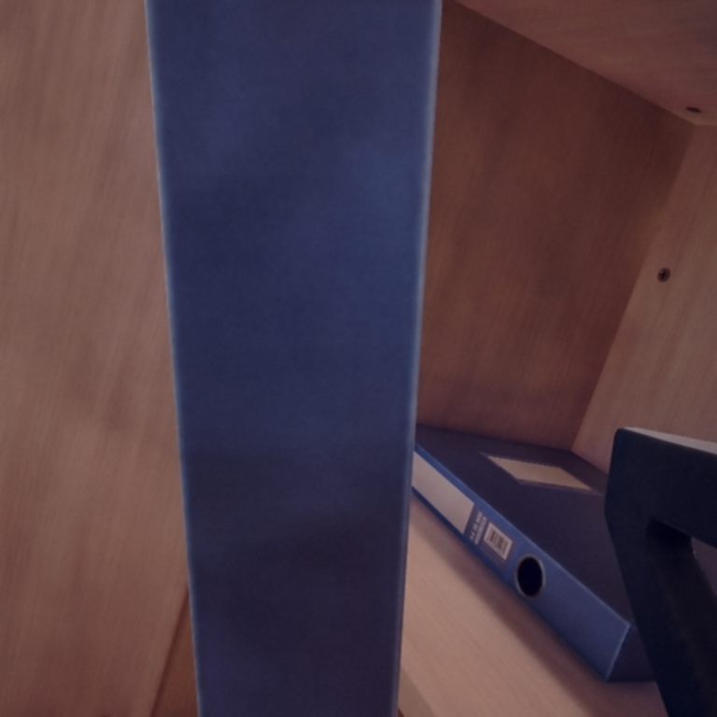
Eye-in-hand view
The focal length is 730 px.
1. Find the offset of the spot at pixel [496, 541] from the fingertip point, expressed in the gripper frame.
right 10.4 cm, then down 25.5 cm, then forward 33.3 cm
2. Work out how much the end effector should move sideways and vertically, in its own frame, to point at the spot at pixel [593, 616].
right 14.5 cm, then down 24.4 cm
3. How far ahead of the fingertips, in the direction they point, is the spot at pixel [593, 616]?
approx. 24.7 cm
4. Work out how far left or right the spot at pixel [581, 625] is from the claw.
right 14.0 cm
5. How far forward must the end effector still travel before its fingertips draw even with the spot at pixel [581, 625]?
approx. 25.0 cm
